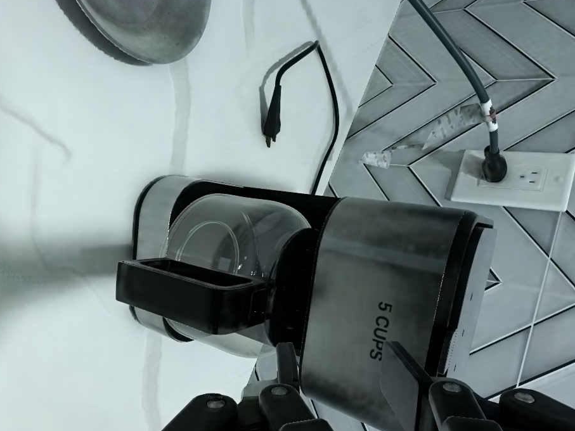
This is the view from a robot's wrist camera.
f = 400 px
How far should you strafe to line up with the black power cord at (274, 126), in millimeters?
14 millimeters left.
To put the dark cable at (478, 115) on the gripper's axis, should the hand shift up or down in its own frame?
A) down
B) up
B)
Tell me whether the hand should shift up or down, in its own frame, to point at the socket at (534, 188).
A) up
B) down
A)
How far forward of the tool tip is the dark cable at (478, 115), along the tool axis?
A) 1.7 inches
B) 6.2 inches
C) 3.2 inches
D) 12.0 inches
D)
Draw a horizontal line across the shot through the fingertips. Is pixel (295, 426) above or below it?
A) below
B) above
A)
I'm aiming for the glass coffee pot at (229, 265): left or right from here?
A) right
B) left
B)
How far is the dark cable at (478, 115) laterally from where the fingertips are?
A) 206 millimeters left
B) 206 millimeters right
B)
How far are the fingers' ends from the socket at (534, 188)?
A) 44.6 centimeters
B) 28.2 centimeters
A)
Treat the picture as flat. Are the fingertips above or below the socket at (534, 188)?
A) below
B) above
A)
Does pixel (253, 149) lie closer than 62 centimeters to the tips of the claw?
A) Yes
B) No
A)
